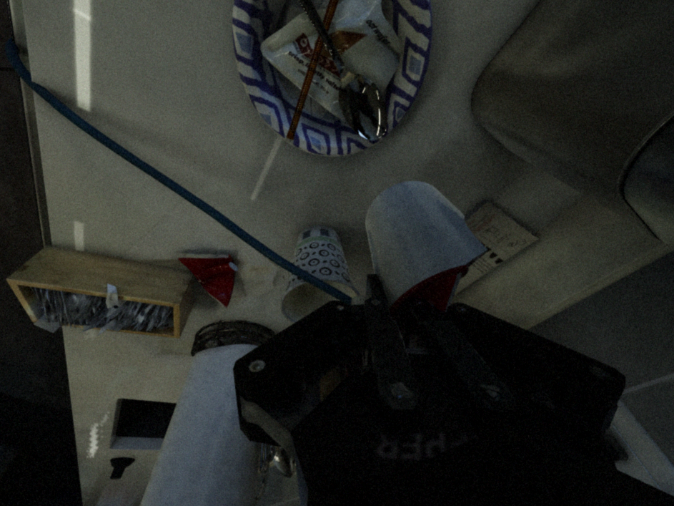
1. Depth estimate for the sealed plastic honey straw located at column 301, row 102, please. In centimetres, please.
It's about 20.5 cm away.
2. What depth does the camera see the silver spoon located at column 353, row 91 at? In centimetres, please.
Around 21.4 cm.
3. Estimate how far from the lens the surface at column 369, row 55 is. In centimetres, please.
It's roughly 19.9 cm from the lens.
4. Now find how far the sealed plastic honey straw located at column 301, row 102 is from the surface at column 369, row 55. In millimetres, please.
My estimate is 66 mm.
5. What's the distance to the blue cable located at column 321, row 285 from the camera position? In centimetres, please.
Roughly 23.5 cm.
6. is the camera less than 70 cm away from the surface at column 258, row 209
yes
